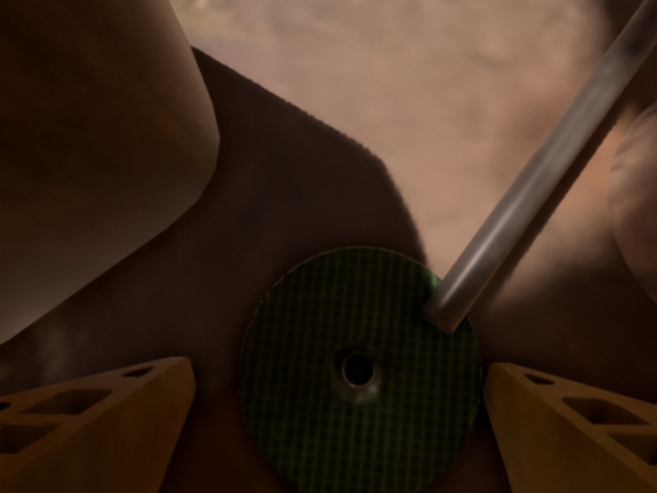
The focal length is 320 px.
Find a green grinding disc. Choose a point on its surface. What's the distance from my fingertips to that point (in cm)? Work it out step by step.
Where the fingertips would meet: at (338, 374), depth ≈ 9.3 cm
Green grinding disc: at (339, 432), depth ≈ 9.2 cm
Ahead = object depth − fingertip depth = 9.2 − 9.3 = -0.1 cm
Right of the fingertips ≈ 0.0 cm
Down from the fingertips ≈ 1.7 cm
Distance = √(ahead² + right² + down²) = √((-0.1)² + 0.0² + 1.7²) = 1.7 cm
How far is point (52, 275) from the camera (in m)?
0.08
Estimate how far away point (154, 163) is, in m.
0.07
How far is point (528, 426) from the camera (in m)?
0.07
